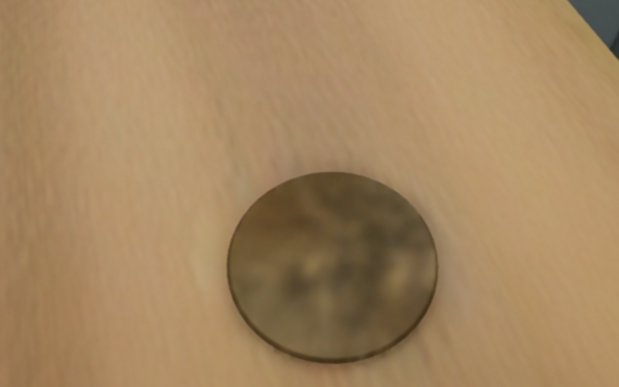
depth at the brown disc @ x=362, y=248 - 142 millimetres
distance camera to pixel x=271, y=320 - 133 millimetres
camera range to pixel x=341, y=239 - 143 millimetres
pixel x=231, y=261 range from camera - 141 millimetres
